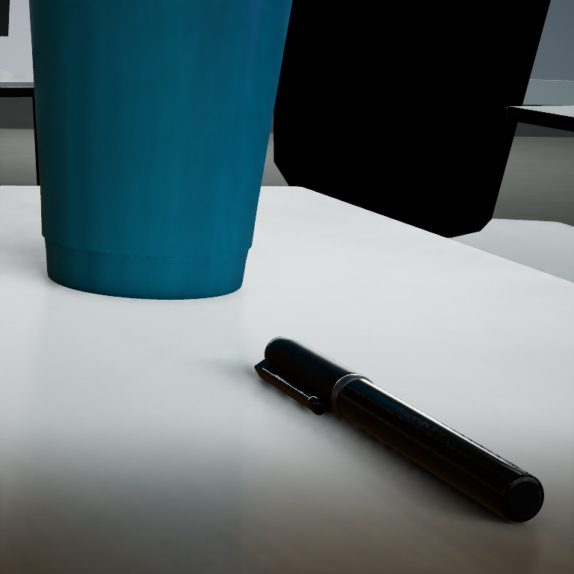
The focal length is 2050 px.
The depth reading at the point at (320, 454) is 48 centimeters.
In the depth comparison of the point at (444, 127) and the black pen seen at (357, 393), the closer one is the black pen seen at (357, 393).
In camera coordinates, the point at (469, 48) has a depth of 189 centimeters.
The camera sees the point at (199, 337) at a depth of 60 centimeters.
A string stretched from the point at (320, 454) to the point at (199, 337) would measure 13 centimeters.
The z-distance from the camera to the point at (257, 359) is 58 centimeters.
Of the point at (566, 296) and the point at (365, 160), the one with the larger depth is the point at (365, 160).
